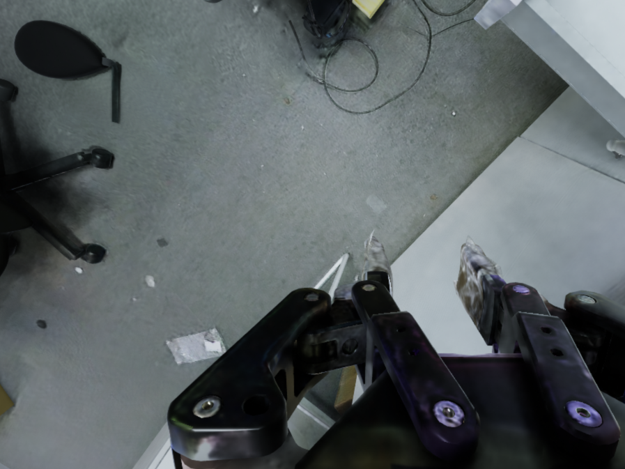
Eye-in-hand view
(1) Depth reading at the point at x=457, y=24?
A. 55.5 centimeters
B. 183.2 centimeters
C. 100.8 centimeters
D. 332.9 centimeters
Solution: C
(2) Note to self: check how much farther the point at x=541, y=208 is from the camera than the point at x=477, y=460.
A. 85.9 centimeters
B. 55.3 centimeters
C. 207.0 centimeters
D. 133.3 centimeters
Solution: B
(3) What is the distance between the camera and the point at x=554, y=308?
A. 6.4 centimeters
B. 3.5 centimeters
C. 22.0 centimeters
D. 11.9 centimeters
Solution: D
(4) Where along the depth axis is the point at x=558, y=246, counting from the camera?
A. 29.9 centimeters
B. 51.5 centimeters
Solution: B
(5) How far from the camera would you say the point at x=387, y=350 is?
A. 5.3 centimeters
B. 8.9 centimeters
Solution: B
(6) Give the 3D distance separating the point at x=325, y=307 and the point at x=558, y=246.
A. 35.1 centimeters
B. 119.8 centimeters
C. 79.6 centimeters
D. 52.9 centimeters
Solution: D
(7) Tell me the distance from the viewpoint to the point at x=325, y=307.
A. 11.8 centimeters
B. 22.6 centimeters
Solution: A
